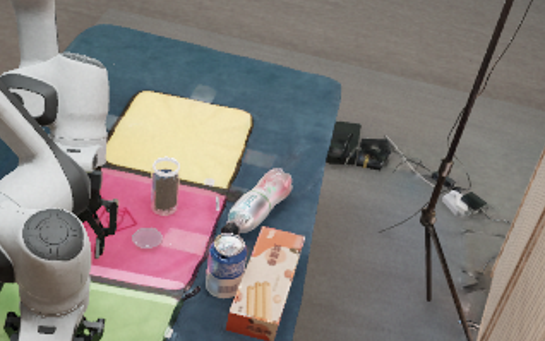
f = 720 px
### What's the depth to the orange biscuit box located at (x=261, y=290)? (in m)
Depth: 1.26 metres.

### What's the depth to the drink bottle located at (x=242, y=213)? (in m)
Depth: 1.40 metres.

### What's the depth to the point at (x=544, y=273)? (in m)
Depth: 1.52 metres.

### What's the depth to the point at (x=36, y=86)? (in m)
Depth: 1.17 metres.

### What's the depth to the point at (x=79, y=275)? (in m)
Depth: 0.93 metres.

